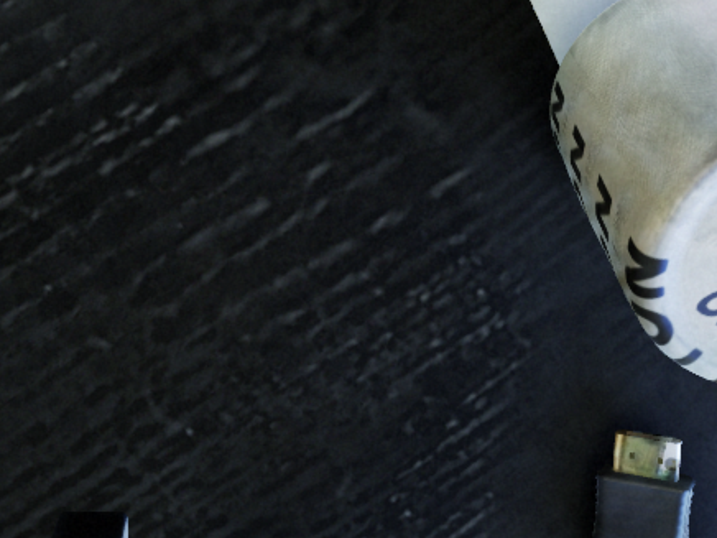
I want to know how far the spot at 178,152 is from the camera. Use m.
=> 0.299 m.
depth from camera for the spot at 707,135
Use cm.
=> 22.3 cm.
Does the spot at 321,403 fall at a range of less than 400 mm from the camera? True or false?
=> True.
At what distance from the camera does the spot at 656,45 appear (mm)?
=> 258 mm.
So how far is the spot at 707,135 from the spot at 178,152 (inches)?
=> 4.7 in.
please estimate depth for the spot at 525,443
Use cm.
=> 31.8 cm.
